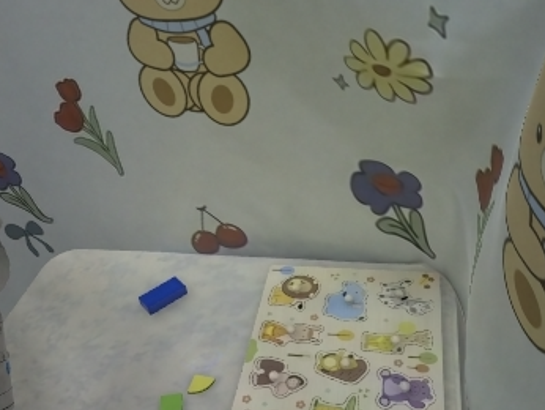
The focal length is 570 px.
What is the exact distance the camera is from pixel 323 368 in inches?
25.37

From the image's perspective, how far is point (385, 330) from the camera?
68.3cm

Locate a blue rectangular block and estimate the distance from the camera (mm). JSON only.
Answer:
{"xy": [148, 303], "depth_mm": 749}

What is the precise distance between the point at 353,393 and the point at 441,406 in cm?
9.1

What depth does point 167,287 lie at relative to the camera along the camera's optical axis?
77.1cm

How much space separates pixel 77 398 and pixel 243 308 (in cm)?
23.7

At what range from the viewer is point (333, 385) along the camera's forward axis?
0.624 m

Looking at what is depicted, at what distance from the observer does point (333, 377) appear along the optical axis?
63.2cm

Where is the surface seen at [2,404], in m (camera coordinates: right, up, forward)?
(-0.218, -0.161, 0.430)

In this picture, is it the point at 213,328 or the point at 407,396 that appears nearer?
the point at 407,396

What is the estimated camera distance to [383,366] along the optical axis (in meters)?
0.639

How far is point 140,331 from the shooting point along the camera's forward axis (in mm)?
727

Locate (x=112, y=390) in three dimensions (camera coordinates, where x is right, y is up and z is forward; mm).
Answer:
(-192, -224, 652)

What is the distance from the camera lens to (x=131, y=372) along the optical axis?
671mm

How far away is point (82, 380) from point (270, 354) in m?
0.234

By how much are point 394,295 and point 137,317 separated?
1.120 ft
